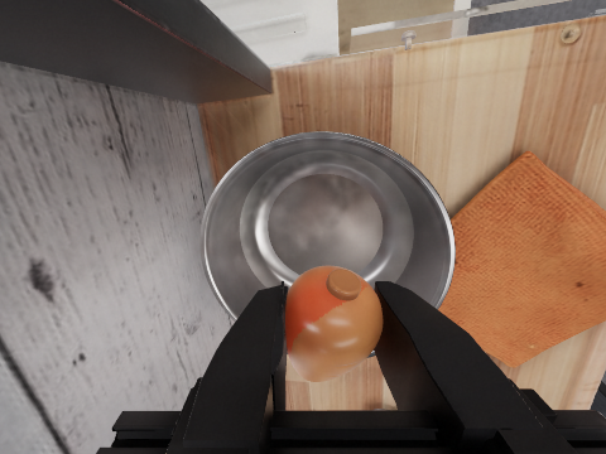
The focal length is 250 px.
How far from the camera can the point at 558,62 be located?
119mm

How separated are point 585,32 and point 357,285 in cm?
15.7

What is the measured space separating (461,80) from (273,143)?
10.2 centimetres

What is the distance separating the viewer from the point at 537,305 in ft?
0.49

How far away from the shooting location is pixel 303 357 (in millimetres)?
74

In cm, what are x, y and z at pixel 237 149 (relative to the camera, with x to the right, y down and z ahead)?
(-4.1, -4.9, 15.3)

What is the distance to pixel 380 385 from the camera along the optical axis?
20.2 centimetres

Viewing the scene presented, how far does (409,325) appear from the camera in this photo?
0.210 ft

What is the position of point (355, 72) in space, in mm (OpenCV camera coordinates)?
(27, -82, 131)

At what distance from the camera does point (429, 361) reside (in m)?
0.05

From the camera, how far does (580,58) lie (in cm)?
11.8

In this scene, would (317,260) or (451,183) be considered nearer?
(451,183)

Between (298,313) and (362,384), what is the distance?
17.5 centimetres

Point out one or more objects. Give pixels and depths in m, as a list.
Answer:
- orange carrot [314,308]: 0.071 m
- orange cloth [578,261]: 0.136 m

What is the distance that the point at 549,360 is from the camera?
0.568ft

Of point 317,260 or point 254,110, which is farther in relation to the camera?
point 317,260

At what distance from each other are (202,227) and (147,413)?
3.19 inches
